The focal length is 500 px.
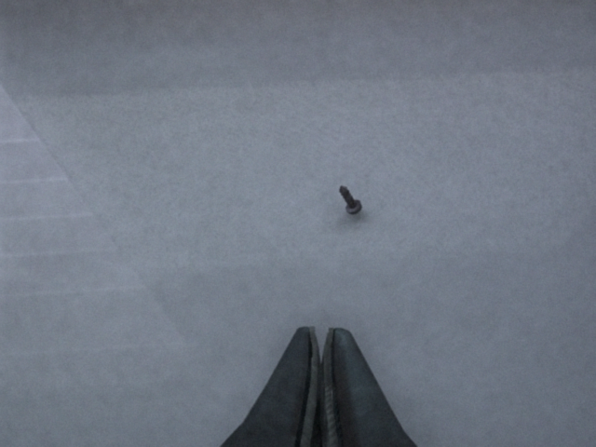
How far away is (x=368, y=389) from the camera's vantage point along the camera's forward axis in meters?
0.072

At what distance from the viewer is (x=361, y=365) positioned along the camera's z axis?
0.080 meters

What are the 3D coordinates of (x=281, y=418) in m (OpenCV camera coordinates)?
(-0.002, 0.025, 0.064)

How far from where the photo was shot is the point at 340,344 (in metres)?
0.088

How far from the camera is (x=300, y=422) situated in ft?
0.207

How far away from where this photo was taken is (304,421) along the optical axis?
0.211ft

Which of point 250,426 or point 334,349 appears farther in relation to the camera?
point 334,349

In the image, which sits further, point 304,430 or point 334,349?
point 334,349

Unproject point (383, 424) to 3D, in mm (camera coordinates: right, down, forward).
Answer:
(11, 25, 63)

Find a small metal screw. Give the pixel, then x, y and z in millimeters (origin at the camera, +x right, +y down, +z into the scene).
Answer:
(353,205), at (15, -5, 132)

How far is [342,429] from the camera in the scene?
62mm

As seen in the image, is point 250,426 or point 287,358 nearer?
point 250,426

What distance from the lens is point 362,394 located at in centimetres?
7.1

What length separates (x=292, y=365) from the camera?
0.079 m

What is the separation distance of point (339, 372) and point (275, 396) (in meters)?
0.013
